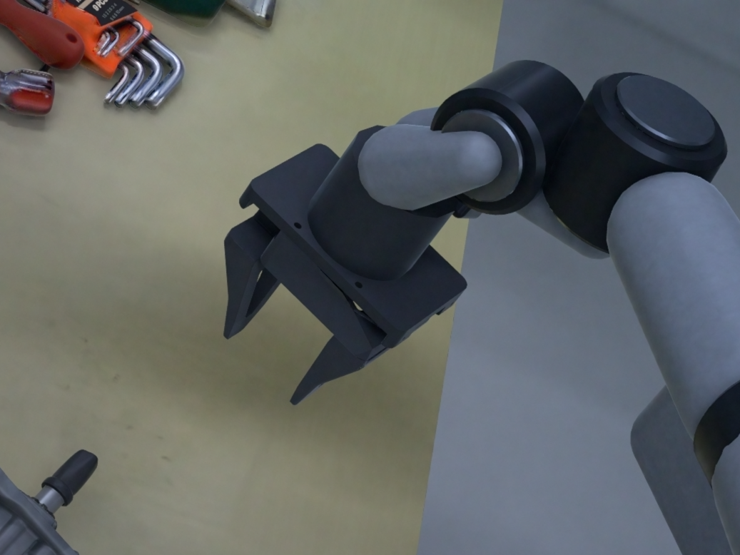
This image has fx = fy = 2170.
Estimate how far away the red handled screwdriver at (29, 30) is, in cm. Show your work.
Real span ≈ 2.2 cm
Edge pixels: (22, 42), (42, 13)
Span in the image = sqrt((42 - 22)^2 + (42 - 13)^2) = 35 px
Distance = focal length * real span / span in the image = 2170 * 2.2 / 35 = 136.4 cm
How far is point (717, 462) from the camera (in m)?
0.811
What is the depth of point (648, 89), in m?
0.922
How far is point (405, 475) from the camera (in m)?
1.268
